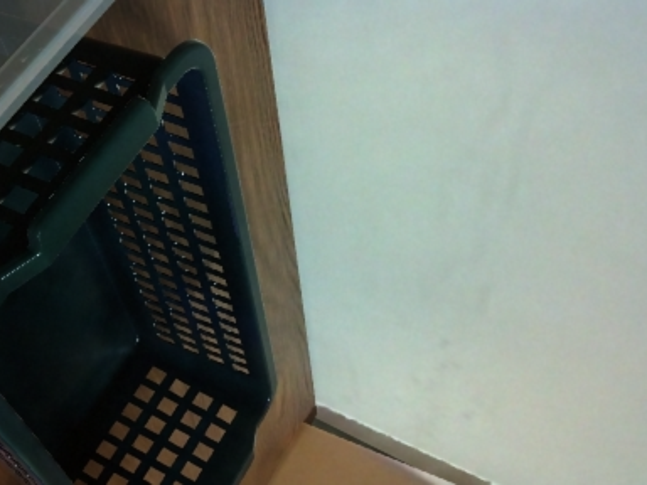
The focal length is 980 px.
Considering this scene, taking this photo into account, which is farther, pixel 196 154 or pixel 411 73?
pixel 411 73

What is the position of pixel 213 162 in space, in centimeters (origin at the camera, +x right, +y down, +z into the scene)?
(-4.0, -2.9, 35.6)

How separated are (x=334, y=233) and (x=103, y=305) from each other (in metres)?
0.251

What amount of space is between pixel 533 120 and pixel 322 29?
124mm

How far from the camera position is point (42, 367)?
18.48 inches

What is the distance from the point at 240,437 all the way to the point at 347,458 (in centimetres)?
49.1

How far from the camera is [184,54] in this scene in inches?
11.64

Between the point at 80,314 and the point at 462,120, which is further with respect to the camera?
the point at 462,120

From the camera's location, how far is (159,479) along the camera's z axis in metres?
0.697

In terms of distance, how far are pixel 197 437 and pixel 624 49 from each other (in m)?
0.292

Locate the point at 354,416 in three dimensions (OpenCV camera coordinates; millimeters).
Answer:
(33, 182, 1026)

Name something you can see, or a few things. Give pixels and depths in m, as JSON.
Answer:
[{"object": "dark plastic basket", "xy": [37, 270], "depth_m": 0.263}]

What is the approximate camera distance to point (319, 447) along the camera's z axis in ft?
3.320

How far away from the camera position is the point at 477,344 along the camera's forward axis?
2.450 ft

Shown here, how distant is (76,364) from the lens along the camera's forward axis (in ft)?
1.639

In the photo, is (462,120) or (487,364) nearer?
(462,120)

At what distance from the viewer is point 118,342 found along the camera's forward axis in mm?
534

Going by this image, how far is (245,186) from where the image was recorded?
62.2cm
